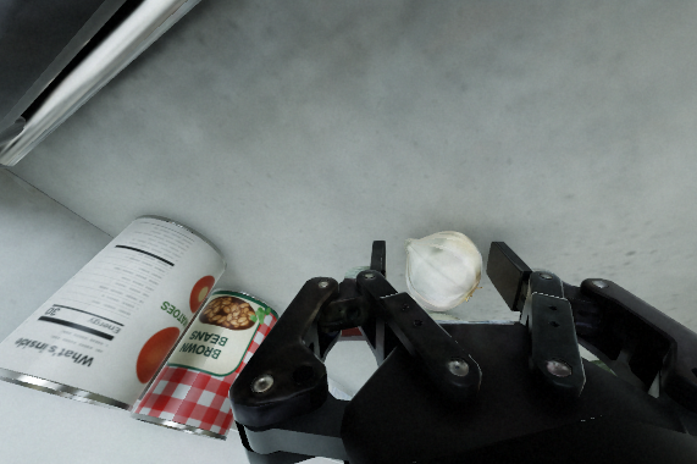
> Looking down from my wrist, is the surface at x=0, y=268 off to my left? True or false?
true
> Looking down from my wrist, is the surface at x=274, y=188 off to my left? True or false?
true
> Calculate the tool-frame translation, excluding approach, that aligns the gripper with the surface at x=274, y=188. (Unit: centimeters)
Move 9.6 centimeters to the left and 3.6 centimeters up.
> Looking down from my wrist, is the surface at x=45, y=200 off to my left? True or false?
true
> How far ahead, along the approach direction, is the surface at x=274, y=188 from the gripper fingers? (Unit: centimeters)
1.3 centimeters ahead.
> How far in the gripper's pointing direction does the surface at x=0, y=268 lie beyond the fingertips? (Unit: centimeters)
Looks like 1.2 centimeters.
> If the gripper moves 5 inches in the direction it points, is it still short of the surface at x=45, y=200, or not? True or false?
false
